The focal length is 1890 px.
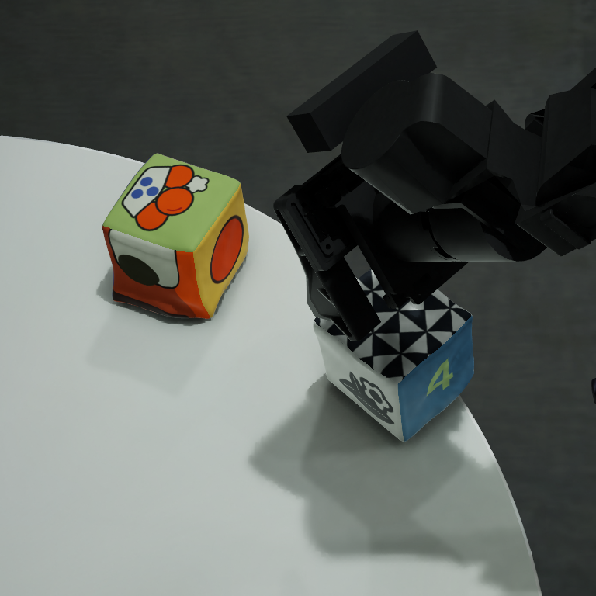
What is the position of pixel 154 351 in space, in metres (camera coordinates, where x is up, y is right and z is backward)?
(-0.039, -0.105, -1.372)

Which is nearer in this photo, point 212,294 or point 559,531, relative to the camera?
point 212,294

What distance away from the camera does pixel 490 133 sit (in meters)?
1.01

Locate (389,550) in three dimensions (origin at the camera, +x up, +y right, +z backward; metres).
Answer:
(-0.168, 0.061, -1.253)

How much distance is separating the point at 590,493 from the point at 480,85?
0.64 m

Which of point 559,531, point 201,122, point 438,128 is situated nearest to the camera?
point 438,128

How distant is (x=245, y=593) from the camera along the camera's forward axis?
1.24 meters

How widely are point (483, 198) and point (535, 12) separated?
160.4 cm

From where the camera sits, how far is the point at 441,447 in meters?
1.30

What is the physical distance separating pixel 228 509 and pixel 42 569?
13.1 centimetres

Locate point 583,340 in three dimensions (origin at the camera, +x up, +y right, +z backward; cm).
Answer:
(-5.0, 34.0, -224.0)

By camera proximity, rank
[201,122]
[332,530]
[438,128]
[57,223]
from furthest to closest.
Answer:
[201,122] > [57,223] > [332,530] > [438,128]

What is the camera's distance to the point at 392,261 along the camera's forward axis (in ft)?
3.70

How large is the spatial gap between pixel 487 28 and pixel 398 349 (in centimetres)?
139.1

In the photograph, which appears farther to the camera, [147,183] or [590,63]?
[590,63]

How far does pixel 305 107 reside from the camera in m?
1.07

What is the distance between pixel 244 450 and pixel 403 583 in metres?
0.15

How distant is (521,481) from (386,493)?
34.37 inches

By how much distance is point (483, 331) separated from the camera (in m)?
2.26

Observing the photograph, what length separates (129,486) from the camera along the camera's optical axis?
1.30 m

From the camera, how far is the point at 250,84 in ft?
8.35

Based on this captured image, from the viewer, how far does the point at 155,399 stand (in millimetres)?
1346

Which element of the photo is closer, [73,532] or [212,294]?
[73,532]
